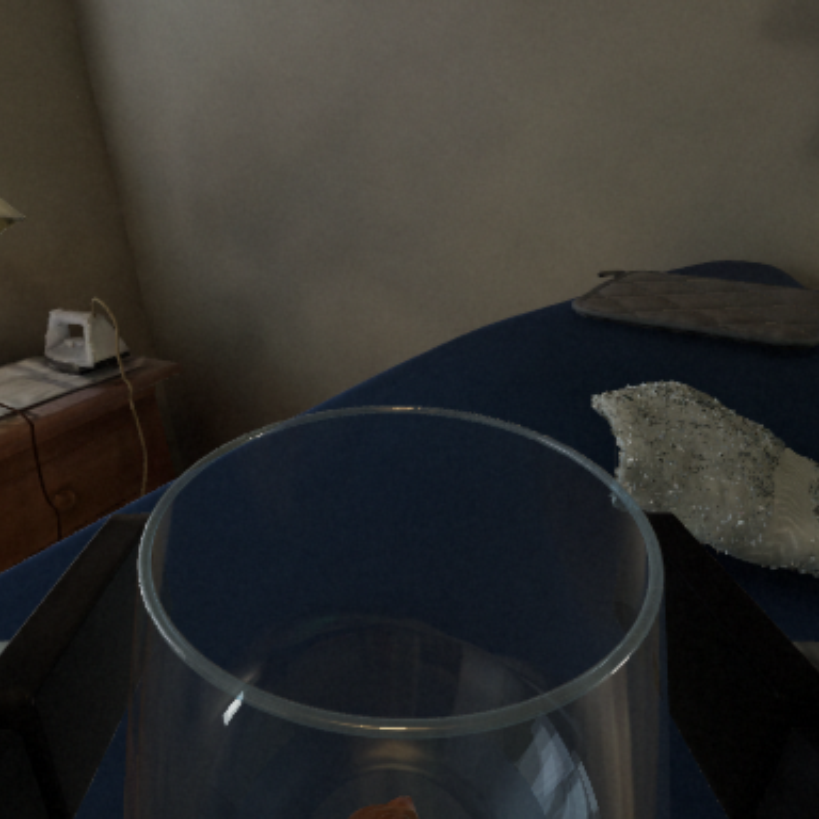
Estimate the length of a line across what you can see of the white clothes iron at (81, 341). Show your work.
Actual size: about 13.8 cm
Endpoints: (81, 311), (81, 374)
Apparent size = 374 - 311 = 63 px
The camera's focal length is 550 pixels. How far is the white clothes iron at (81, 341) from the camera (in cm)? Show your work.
Depth = focal length * actual size / apparent size = 550 * 13.8 / 63 = 120.5 cm
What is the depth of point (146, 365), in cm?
124.8
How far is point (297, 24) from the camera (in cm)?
100.3
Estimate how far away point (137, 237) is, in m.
1.540
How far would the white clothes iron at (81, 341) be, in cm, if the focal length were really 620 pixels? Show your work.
Depth = focal length * actual size / apparent size = 620 * 13.8 / 63 = 135.8 cm
